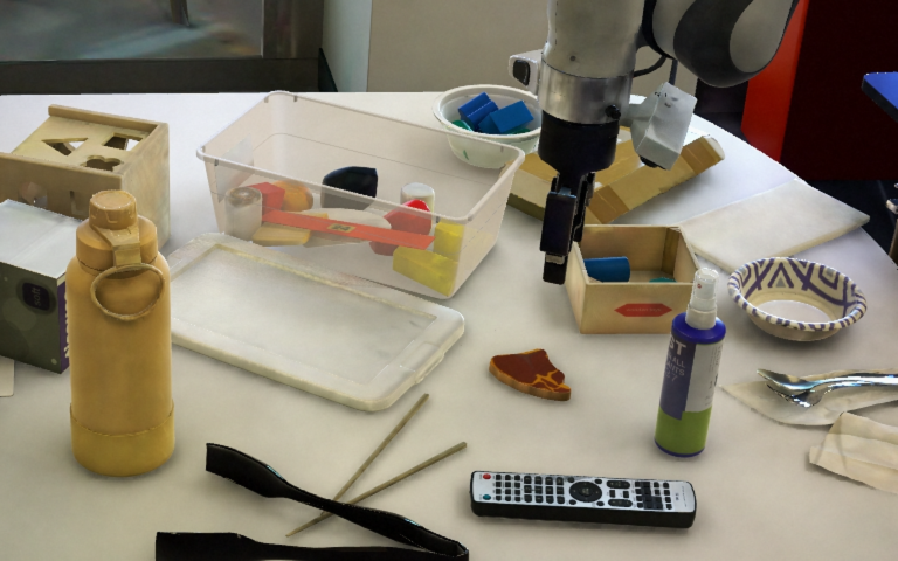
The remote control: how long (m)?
0.21

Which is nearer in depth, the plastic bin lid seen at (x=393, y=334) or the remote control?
remote control

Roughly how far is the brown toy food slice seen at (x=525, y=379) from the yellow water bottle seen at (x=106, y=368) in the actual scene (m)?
0.44

